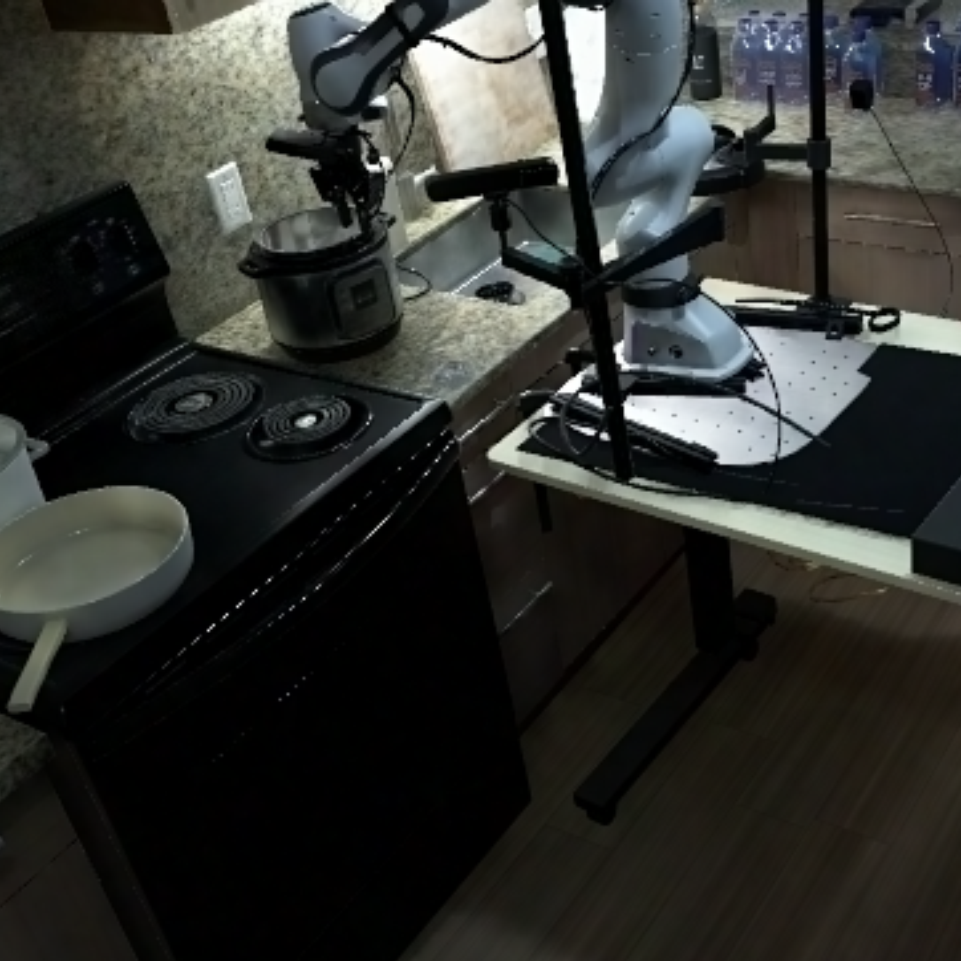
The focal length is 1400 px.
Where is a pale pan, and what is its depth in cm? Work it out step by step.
Pixel: (99, 574)
Edge pixels: (0, 630), (169, 496)
Apparent size = sqrt((169 - 0)^2 + (630 - 496)^2) = 216 px
Actual size ≈ 28.1 cm
Distance = focal length * actual size / apparent size = 1400 * 28.1 / 216 = 182.1 cm
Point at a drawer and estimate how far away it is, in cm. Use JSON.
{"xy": [856, 216], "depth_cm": 285.6}
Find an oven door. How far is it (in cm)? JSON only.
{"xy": [216, 760], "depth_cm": 187.1}
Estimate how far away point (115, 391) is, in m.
2.282
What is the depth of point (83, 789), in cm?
176.0
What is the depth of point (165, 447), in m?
2.122
